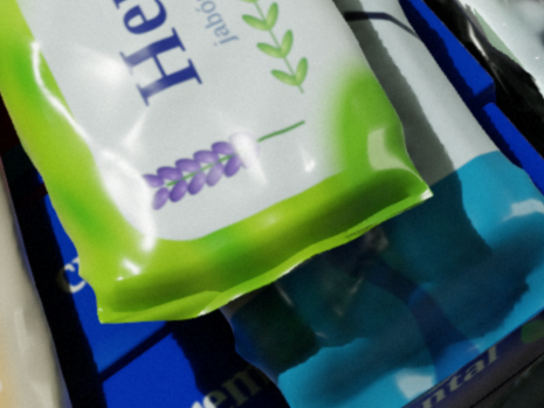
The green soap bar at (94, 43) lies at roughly 666 millimetres from the camera.
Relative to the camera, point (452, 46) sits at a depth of 716 millimetres.
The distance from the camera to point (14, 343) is 674 millimetres.
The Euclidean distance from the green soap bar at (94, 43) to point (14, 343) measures 54 millimetres.
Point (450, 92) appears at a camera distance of 692 millimetres.
